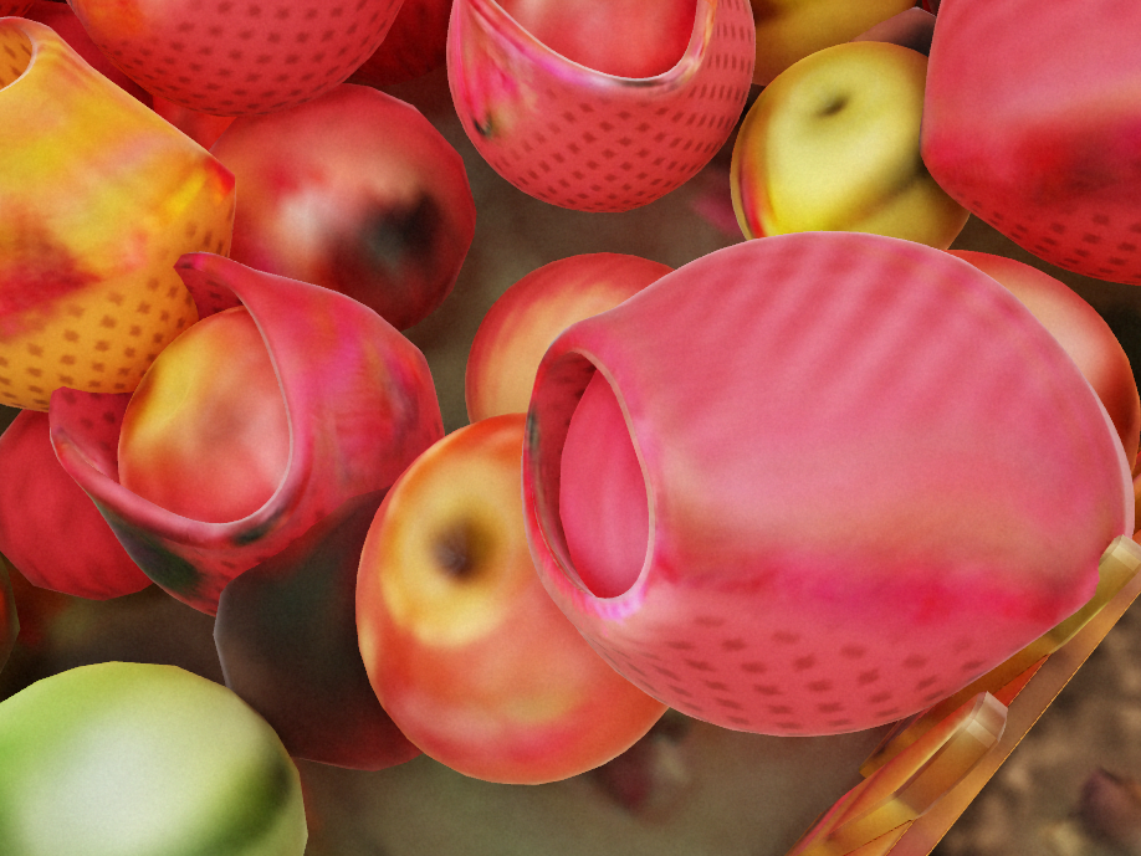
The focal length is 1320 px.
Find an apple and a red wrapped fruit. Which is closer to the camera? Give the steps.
Apple: pixel (184, 456), depth ≈ 28.6 cm
Red wrapped fruit: pixel (832, 524), depth ≈ 18.3 cm
Depths: 18.3 < 28.6
Answer: red wrapped fruit
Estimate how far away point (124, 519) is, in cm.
29.1
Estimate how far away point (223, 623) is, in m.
0.290
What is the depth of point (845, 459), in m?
0.184
